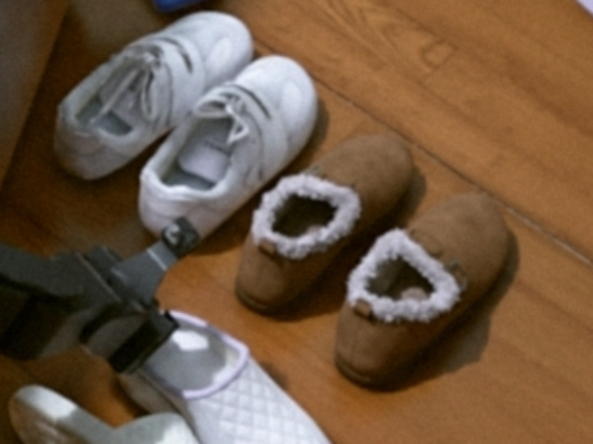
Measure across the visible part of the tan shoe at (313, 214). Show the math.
Real size ≈ 9.1 cm
Edge pixels: (281, 179), (345, 248)
Apparent size = √((345 - 281)² + (248 - 179)²) = 94 px
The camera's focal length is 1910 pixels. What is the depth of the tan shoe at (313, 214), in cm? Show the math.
Depth = focal length × real size / apparent size = 1910 × 9.1 / 94 = 184.9 cm
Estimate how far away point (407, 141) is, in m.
1.98
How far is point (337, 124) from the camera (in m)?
1.98
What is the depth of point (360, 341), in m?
1.78
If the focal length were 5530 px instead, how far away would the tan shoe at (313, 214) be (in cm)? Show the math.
Depth = focal length × real size / apparent size = 5530 × 9.1 / 94 = 535.4 cm
